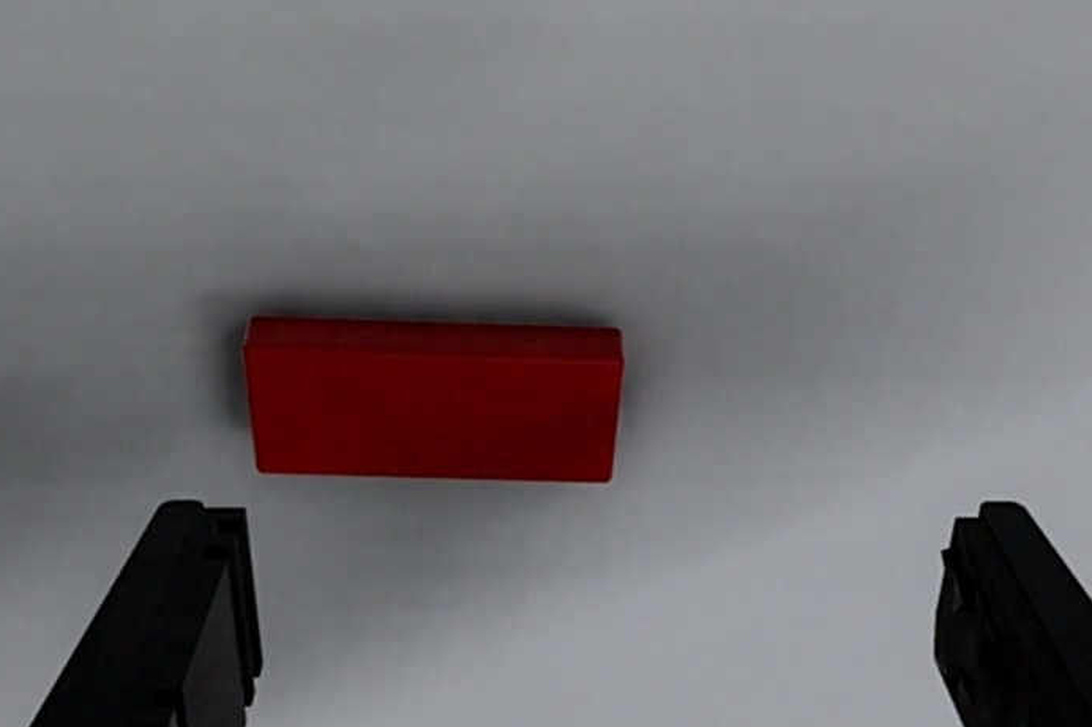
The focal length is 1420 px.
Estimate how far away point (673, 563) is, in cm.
19.1
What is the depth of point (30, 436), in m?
0.175
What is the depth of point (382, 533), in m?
0.187
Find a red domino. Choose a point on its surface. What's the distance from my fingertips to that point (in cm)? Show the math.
Where the fingertips would meet: pixel (589, 584), depth ~ 12.1 cm
Red domino: pixel (444, 418), depth ~ 16.4 cm
Ahead = object depth - fingertip depth = 16.4 - 12.1 = 4.3 cm
Right of the fingertips ~ -1.5 cm
Down from the fingertips ~ -1.5 cm
Distance = sqrt(ahead**2 + right**2 + down**2) = sqrt(4.3**2 + (-1.5)**2 + (-1.5)**2) = 4.8 cm
